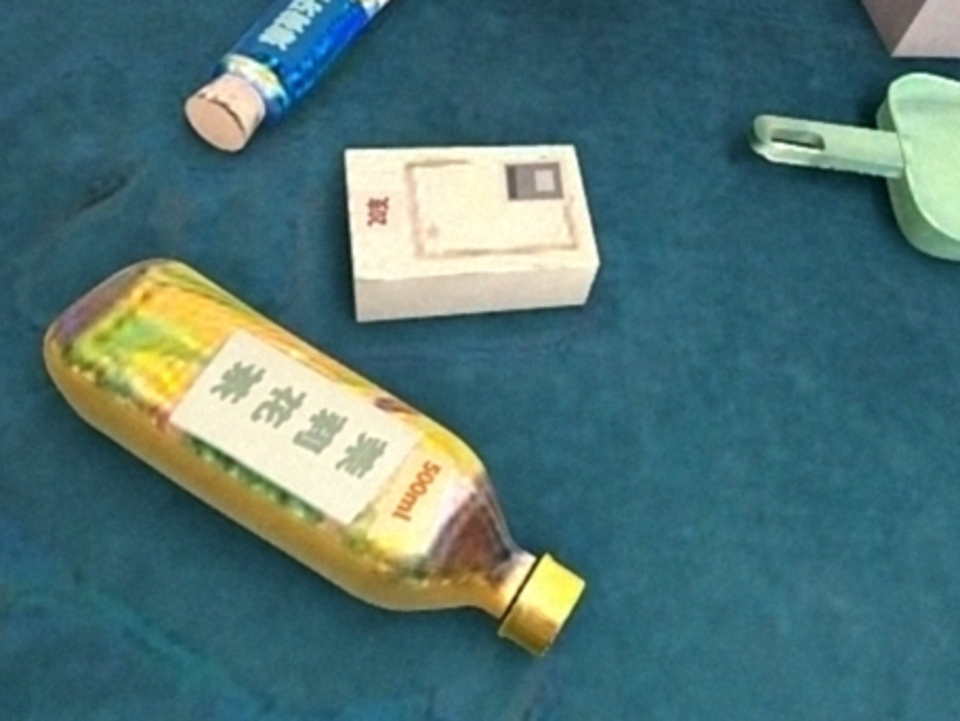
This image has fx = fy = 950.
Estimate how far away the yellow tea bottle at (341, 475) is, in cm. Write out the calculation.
Actual size ≈ 19.0 cm
Opposite edges: (71, 305), (520, 588)
Apparent size = √((520 - 71)² + (588 - 305)²) = 531 px
Distance = focal length × actual size / apparent size = 950 × 19.0 / 531 = 34.0 cm
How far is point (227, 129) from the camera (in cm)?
44.7
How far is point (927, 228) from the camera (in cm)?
48.4
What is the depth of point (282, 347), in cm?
34.8
